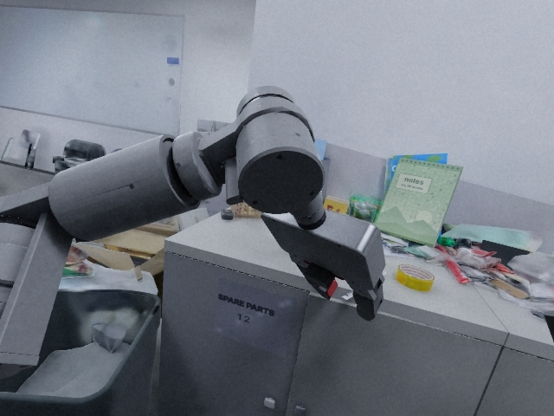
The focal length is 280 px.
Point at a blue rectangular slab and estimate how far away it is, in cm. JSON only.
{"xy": [389, 173], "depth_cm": 109.1}
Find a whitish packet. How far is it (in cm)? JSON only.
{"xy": [467, 256], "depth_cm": 83.0}
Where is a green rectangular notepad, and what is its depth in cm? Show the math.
Pixel: (409, 199)
Endpoints: (403, 239), (431, 162)
Apparent size = √((431 - 403)² + (239 - 162)²) = 82 px
True size ≈ 29.8 cm
Distance = focal length · true size / apparent size = 280 · 29.8 / 82 = 101.8 cm
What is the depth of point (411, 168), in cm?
102.5
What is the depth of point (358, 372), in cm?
66.2
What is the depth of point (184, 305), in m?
0.78
